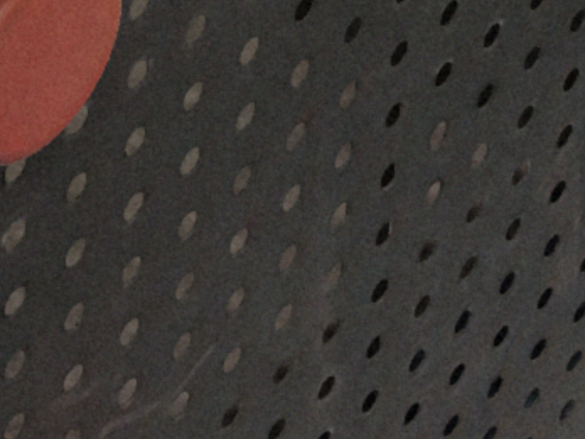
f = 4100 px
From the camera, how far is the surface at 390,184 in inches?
About 32.1 in from the camera.
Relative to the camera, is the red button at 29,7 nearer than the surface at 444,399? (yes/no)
yes
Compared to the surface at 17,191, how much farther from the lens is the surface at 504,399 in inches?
Around 8.6 in, I think.
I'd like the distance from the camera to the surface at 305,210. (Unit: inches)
31.1 in.
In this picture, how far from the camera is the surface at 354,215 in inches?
It's 31.8 in away.
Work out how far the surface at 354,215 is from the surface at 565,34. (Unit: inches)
Approximately 2.8 in.
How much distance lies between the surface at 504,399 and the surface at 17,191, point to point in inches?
Close to 9.5 in.
